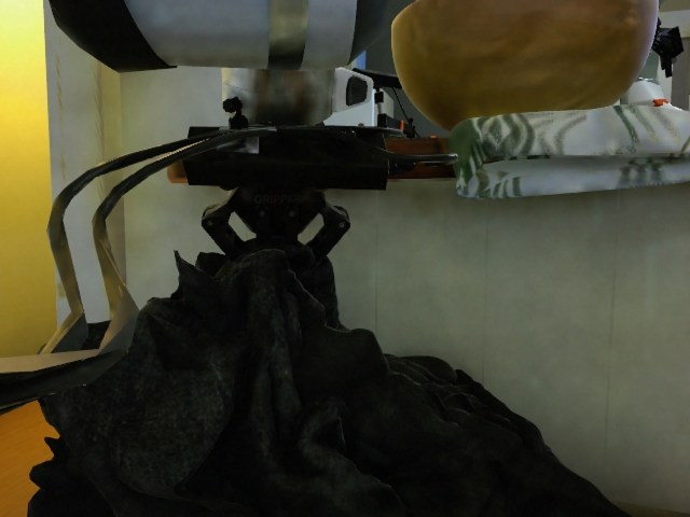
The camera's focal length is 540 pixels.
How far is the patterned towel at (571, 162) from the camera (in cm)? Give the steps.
Physical size ≈ 7.1 cm
Edge pixels: (567, 111), (574, 192)
Size in pixels = √((574 − 567)² + (192 − 111)²) = 81 px
Distance = focal length × physical size ÷ size in pixels = 540 × 7.1 ÷ 81 = 47.3 cm
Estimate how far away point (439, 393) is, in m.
0.475
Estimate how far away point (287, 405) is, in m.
0.411
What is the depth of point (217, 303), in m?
0.439
